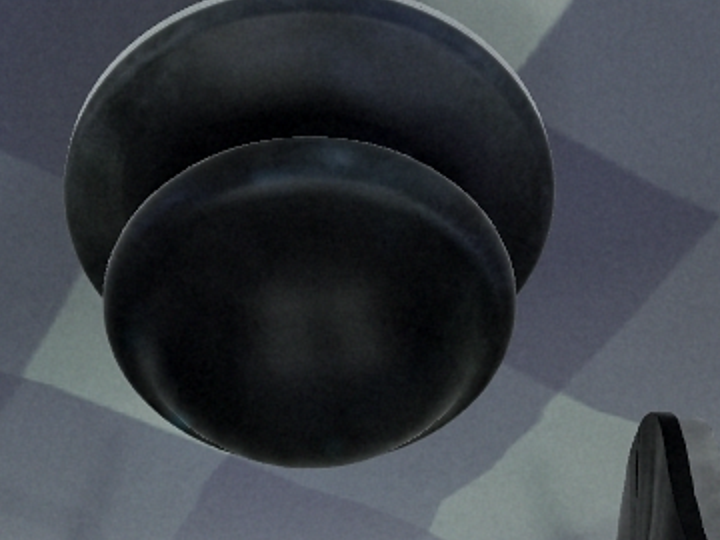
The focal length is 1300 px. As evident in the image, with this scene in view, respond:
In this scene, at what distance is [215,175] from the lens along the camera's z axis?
130 millimetres

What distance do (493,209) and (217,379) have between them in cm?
4.2

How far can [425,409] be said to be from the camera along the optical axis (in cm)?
14.0

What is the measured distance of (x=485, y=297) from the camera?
0.139 m

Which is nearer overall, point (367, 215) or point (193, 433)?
point (367, 215)

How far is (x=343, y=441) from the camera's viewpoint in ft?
0.454

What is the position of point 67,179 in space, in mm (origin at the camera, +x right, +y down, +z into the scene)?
(-35, -11, 153)

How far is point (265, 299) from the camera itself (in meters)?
0.129

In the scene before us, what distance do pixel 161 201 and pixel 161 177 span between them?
1.7cm

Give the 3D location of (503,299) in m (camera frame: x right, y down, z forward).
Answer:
(0.015, 0.003, 0.140)

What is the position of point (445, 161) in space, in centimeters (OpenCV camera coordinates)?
(1.0, -1.2, 14.9)

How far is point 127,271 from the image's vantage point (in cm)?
13.6

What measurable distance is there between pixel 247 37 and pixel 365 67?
1.3 centimetres

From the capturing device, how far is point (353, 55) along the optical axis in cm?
14.2

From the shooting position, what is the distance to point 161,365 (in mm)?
138

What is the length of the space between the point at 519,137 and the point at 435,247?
0.079ft

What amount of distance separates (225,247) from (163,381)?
0.019 meters

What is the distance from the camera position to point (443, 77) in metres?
0.144

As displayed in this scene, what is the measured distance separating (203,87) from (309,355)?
34 millimetres

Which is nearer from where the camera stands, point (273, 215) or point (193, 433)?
point (273, 215)
